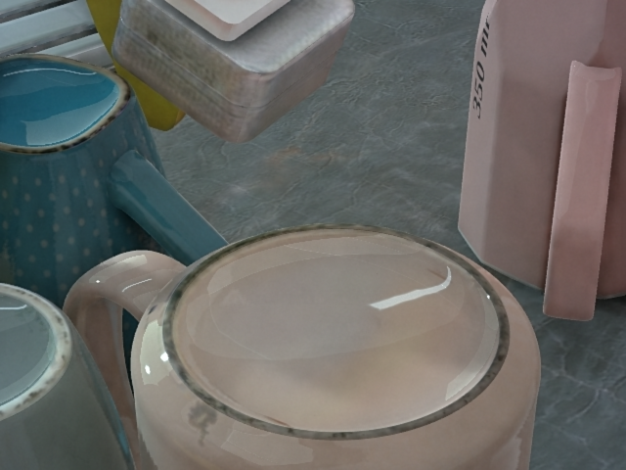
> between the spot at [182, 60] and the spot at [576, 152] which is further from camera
the spot at [576, 152]
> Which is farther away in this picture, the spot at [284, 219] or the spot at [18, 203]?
the spot at [284, 219]
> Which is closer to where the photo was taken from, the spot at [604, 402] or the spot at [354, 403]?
the spot at [354, 403]
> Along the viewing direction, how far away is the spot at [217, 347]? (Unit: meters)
0.356 m
